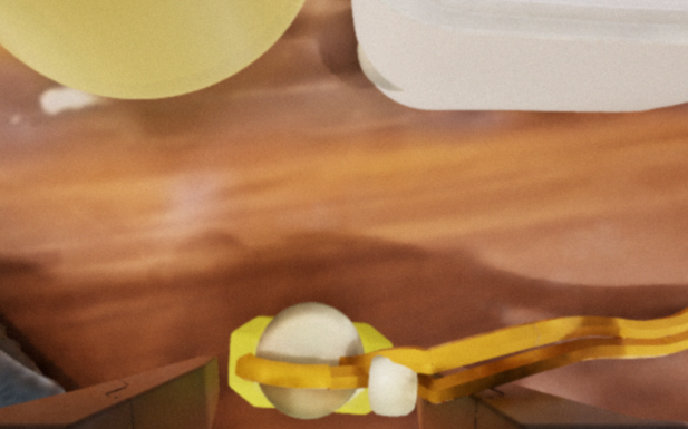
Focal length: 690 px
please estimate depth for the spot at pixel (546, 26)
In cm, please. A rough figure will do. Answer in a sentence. From the lens, the spot at pixel (546, 26) is about 12 cm away.
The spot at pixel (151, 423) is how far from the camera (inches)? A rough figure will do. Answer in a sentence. The distance between the lens and the spot at pixel (151, 423) is 5 in.
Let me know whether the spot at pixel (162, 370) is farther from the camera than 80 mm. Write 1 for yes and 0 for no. 1
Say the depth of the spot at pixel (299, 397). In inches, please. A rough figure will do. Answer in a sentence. The distance from the camera to the spot at pixel (299, 397) is 5 in.
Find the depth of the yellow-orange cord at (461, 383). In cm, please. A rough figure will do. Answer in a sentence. The estimated depth of the yellow-orange cord at (461, 383) from the camera is 12 cm.
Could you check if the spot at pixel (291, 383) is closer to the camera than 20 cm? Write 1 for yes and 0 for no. 1
